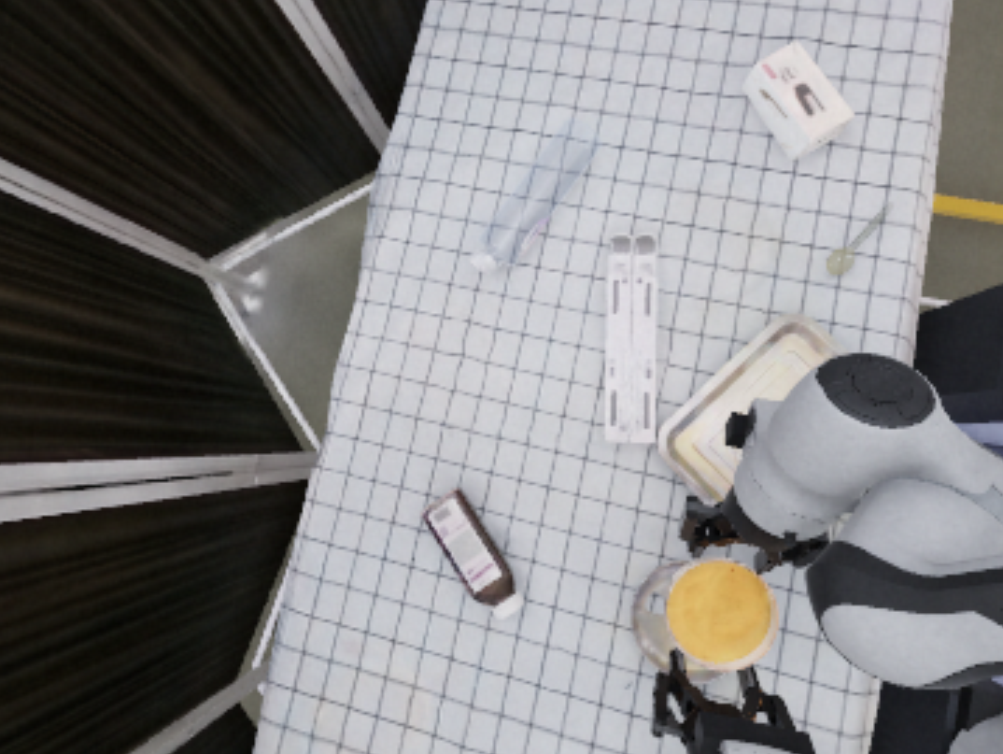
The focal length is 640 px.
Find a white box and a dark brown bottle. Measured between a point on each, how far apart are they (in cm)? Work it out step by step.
White box: pixel (816, 113), depth: about 80.1 cm
Dark brown bottle: pixel (455, 508), depth: about 80.7 cm
Difference in the image plane: about 67.2 cm
Depth difference = 80.7 - 80.1 = 0.6 cm
Distance = sqrt(difference in the image plane^2 + depth difference^2) = sqrt(67.2^2 + 0.6^2) = 67.2 cm
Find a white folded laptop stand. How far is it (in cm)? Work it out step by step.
Pixel: (628, 402)
Edges: (631, 236), (631, 442)
Size in the image = 442 - 236 = 206 px
Actual size: about 27.3 cm
Depth = focal length * actual size / size in the image = 640 * 27.3 / 206 = 84.8 cm
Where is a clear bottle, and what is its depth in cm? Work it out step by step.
Pixel: (564, 175)
Edges: (488, 263), (588, 126)
Size in the image = sqrt((588 - 488)^2 + (263 - 126)^2) = 170 px
Actual size: about 22.1 cm
Depth = focal length * actual size / size in the image = 640 * 22.1 / 170 = 83.2 cm
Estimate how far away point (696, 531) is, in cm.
67.5
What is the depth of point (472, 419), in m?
0.861
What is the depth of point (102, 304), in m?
1.076
